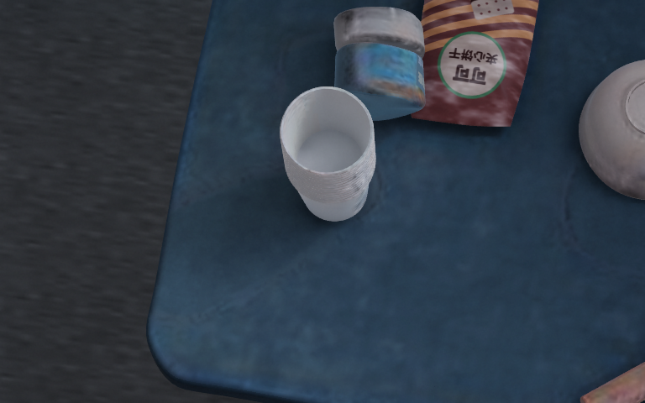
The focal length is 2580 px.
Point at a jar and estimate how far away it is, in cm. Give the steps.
Position in the image: (377, 72)
Edge pixels: (335, 81), (424, 81)
Apparent size = 424 - 335 = 89 px
Actual size: about 7.4 cm
Distance from the camera = focal length * actual size / apparent size = 2580 * 7.4 / 89 = 214.5 cm
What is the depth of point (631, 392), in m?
2.08
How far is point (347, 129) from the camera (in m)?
2.10
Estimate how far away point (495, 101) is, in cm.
216.2
